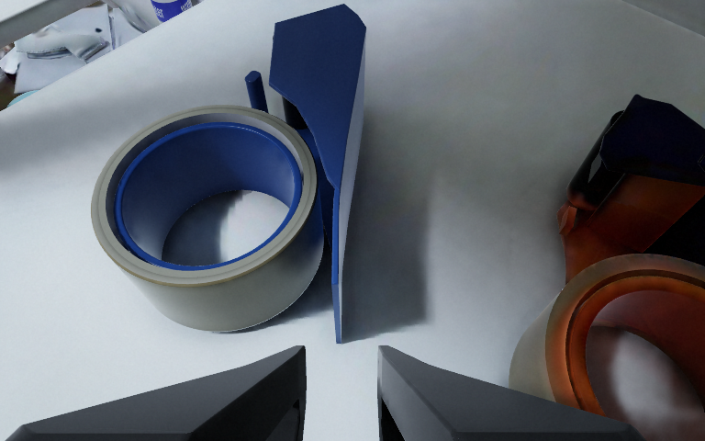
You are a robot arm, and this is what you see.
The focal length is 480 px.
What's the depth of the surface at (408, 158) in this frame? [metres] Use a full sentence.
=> In this image, the depth of the surface at (408, 158) is roughly 0.260 metres.
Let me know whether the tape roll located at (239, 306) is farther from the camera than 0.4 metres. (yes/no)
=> no
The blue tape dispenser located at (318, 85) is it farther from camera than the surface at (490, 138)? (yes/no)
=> no
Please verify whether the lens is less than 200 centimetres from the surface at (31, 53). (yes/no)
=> yes
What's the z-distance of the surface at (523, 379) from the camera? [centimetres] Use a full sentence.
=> From where the picture was taken, the surface at (523, 379) is about 17.5 centimetres away.
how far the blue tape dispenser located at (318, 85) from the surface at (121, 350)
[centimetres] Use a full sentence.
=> distance from the blue tape dispenser located at (318, 85) to the surface at (121, 350) is roughly 14.0 centimetres
